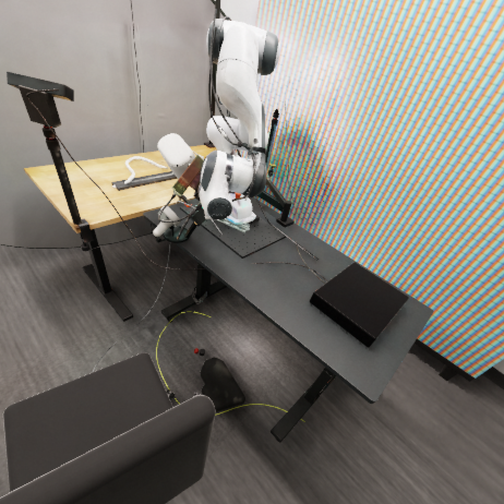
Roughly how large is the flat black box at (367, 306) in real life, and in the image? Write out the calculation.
Real size ≈ 26.8 cm
Edge pixels: (331, 278), (389, 323)
Size in the image = √((389 − 331)² + (323 − 278)²) = 73 px
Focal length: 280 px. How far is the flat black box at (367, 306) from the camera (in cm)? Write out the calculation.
Depth = focal length × real size / size in the image = 280 × 26.8 / 73 = 102.8 cm
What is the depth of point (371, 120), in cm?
153.5
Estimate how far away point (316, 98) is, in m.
1.680
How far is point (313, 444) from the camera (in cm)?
141.6
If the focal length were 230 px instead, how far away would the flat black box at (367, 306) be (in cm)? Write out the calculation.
Depth = focal length × real size / size in the image = 230 × 26.8 / 73 = 84.4 cm
